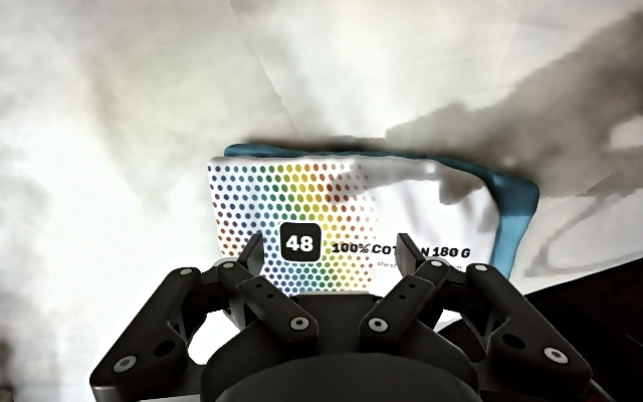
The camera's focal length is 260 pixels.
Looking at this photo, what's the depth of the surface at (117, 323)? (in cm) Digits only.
30.0
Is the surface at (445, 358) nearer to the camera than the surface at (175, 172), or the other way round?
surface at (445, 358)
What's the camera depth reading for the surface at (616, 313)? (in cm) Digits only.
109.0
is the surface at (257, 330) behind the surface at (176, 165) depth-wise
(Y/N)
N
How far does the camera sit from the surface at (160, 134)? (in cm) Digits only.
24.4
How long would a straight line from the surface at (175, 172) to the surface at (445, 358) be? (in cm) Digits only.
26.2
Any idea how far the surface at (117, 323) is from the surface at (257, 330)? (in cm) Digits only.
31.4
